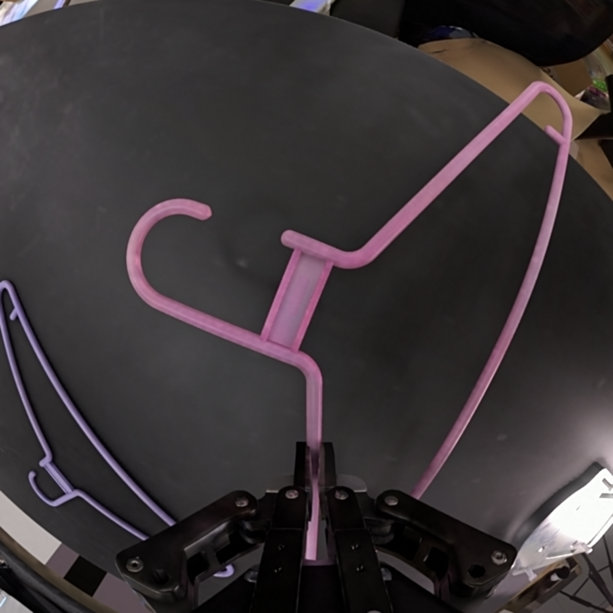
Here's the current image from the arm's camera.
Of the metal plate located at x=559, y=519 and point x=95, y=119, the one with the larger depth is the metal plate located at x=559, y=519.
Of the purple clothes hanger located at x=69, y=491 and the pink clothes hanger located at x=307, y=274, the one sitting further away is the purple clothes hanger.
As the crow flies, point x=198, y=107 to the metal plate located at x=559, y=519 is 55.0 cm.
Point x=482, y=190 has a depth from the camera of 17.9 cm.
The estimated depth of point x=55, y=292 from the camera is 19.1 cm.
